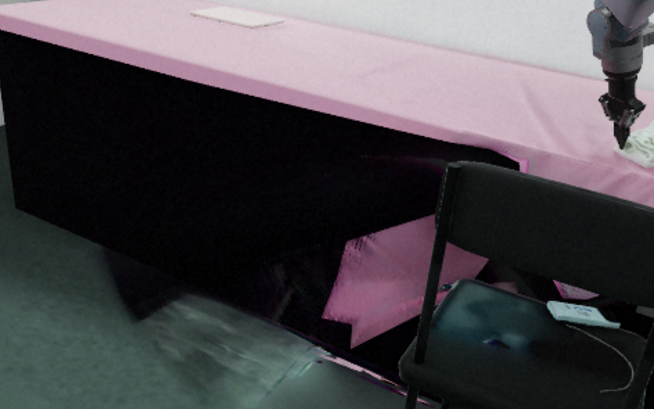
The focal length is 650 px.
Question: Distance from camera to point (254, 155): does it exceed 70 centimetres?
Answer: yes

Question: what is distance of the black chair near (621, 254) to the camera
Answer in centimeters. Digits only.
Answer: 97

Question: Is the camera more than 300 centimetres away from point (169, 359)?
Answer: no

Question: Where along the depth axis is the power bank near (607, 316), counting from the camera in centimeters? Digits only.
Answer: 138

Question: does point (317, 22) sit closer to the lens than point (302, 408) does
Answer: no

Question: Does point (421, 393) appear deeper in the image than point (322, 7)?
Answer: no

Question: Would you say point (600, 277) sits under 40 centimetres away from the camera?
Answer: no

